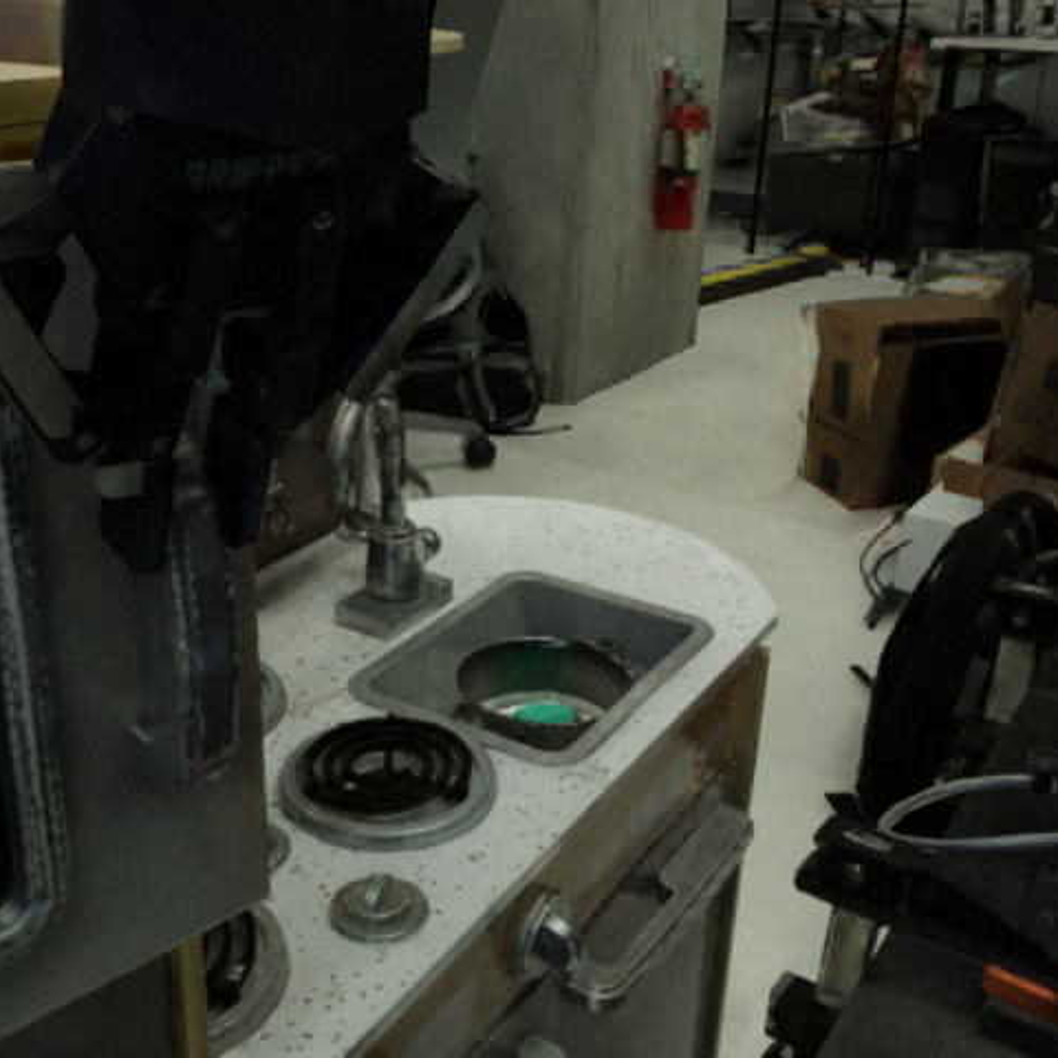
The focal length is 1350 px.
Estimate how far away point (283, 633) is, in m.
1.020
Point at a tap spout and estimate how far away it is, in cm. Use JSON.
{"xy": [395, 461], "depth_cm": 100.0}
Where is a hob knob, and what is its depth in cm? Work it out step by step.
Position in the image: (369, 895)
Edges: (348, 915), (405, 890)
Apparent size = √((405 − 348)² + (915 − 890)²) = 62 px
Real size ≈ 3.4 cm
Distance from the camera = focal length × real size ÷ apparent size = 1350 × 3.4 ÷ 62 = 74.0 cm
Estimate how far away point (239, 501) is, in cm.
34.3
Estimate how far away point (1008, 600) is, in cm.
68.5
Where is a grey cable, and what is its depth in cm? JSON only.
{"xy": [887, 816], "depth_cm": 52.4}
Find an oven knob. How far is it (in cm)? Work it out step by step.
Position in the image: (558, 935)
Edges: (524, 950), (575, 929)
Apparent size = √((575 − 524)² + (950 − 929)²) = 55 px
Real size ≈ 3.1 cm
Distance from the camera = focal length × real size ÷ apparent size = 1350 × 3.1 ÷ 55 = 76.1 cm
